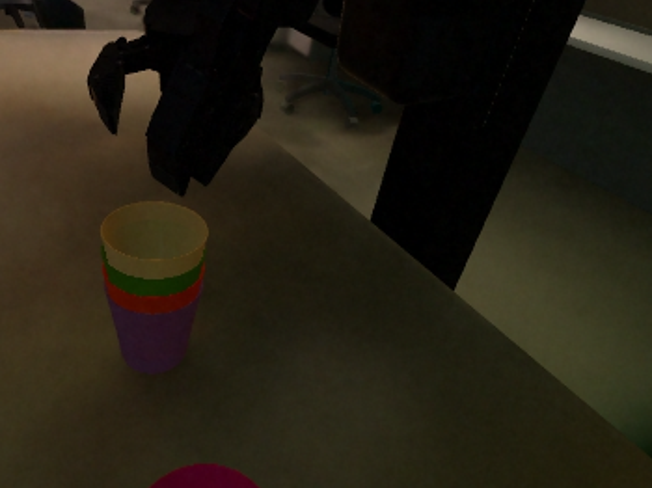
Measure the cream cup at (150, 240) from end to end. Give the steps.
Real size ≈ 7.8 cm
Edges: (102, 240), (206, 240)
Size in pixels = 206 - 102 = 104 px
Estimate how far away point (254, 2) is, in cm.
26.9
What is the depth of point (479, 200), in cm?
94.8
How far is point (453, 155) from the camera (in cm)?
83.6
